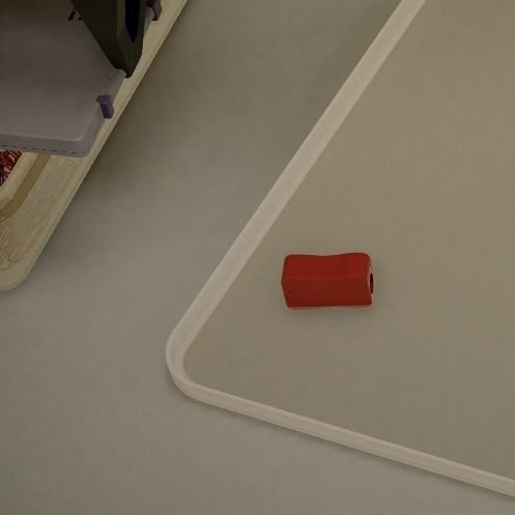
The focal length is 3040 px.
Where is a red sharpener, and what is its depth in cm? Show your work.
Location: (307, 284)
Endpoints: (280, 281), (373, 278)
Apparent size = √((373 - 280)² + (281 - 278)²) = 93 px
Physical size ≈ 3.6 cm
Distance from the camera = focal length · physical size / apparent size = 3040 · 3.6 / 93 = 117.7 cm
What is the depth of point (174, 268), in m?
1.196
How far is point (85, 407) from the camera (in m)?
1.152
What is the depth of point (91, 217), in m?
1.223
